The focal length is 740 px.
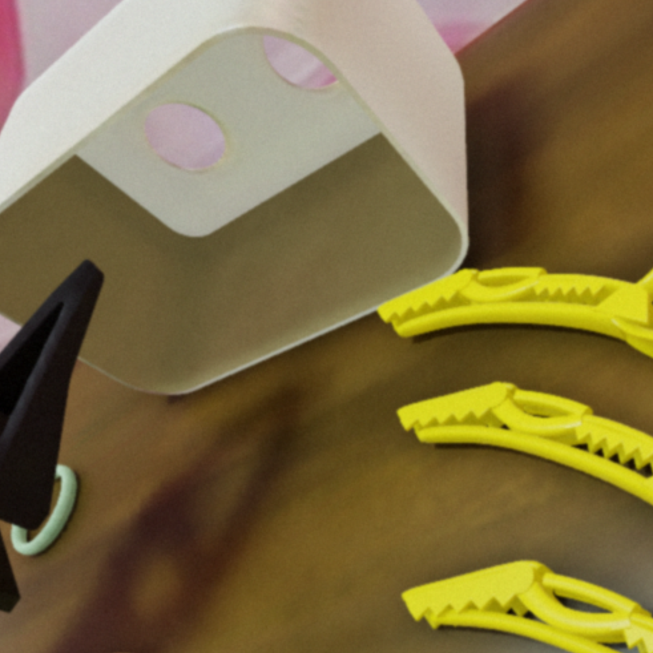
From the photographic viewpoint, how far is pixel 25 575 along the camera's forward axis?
0.336m

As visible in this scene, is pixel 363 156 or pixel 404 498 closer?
pixel 404 498

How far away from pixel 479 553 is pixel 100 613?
168 mm

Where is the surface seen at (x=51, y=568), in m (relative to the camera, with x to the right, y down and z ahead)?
(-0.121, 0.107, 0.324)

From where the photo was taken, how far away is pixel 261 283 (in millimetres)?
328

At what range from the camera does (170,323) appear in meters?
0.348

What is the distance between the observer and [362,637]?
197 millimetres

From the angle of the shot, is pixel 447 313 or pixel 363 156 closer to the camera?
pixel 447 313

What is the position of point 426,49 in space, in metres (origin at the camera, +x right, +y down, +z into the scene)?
(0.034, -0.090, 0.256)

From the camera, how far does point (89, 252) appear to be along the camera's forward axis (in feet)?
1.097

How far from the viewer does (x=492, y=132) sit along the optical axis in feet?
0.923

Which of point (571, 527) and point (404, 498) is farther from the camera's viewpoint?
point (404, 498)

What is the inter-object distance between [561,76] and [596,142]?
0.139 ft

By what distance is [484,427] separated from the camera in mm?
198

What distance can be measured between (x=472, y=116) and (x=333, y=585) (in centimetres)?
18.5

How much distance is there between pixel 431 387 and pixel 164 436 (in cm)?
13.8

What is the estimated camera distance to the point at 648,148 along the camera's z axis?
0.226 metres
